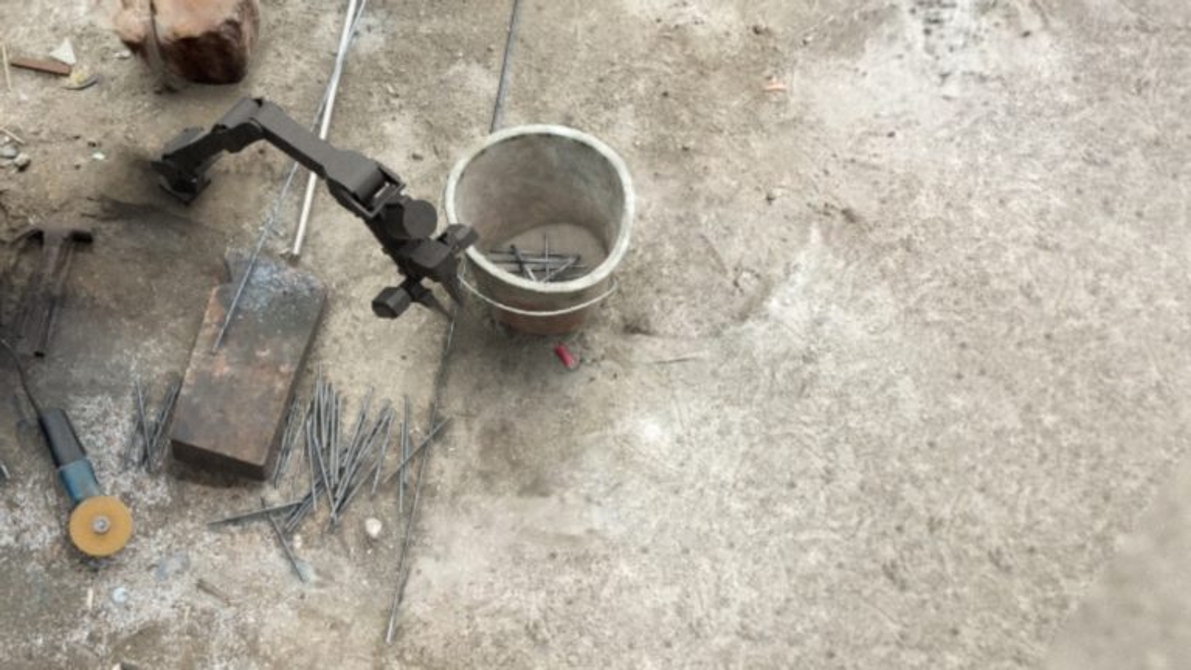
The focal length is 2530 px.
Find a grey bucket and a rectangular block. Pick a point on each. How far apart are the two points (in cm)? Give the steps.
Grey bucket: pixel (566, 189), depth ≈ 409.6 cm
Rectangular block: pixel (279, 306), depth ≈ 399.3 cm
Offset across the image ≈ 49.0 cm
Depth offset = 409.6 − 399.3 = 10.3 cm
Total distance = √(offset across the image² + depth offset²) = √(49.0² + 10.3²) = 50.1 cm
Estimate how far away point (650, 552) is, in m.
3.92
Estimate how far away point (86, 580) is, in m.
3.85
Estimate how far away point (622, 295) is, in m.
4.12
